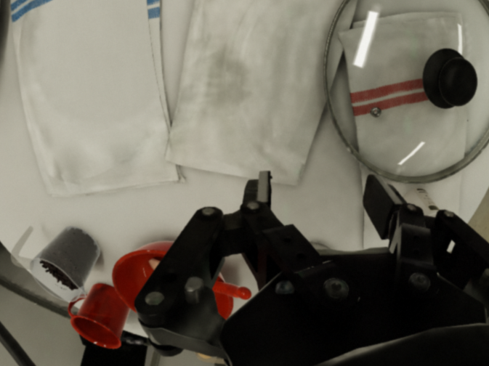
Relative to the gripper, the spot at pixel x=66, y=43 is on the left.
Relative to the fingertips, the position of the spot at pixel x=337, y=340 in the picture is lower.
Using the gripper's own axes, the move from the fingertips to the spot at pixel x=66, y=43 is 249 mm left, 105 mm up and 120 mm forward.
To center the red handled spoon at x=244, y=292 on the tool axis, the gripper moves 52 mm left and 138 mm down.
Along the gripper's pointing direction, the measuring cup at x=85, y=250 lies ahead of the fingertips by 99 mm.
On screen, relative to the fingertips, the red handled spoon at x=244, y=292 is lower.
